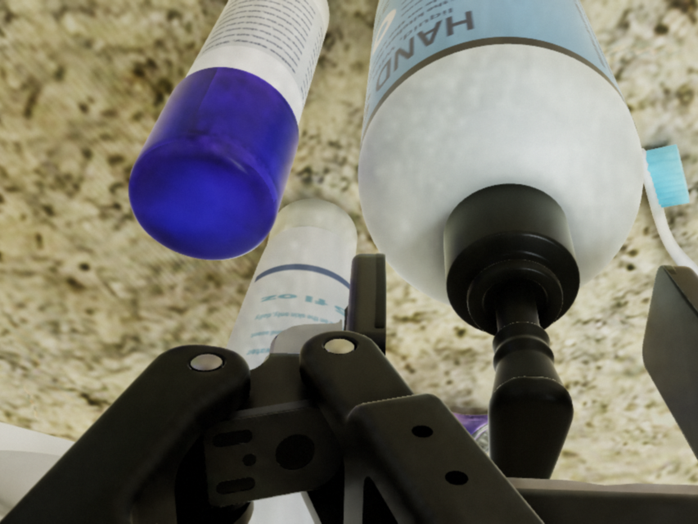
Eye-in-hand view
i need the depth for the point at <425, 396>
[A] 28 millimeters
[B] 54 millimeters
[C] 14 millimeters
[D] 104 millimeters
D
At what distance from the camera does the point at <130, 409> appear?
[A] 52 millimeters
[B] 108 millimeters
B
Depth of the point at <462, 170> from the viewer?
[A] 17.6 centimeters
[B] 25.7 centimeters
A
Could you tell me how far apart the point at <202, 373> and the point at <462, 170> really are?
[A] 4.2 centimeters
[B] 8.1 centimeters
B
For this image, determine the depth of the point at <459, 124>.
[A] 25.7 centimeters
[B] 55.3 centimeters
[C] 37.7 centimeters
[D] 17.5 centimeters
D
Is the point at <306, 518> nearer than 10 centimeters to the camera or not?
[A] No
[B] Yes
A
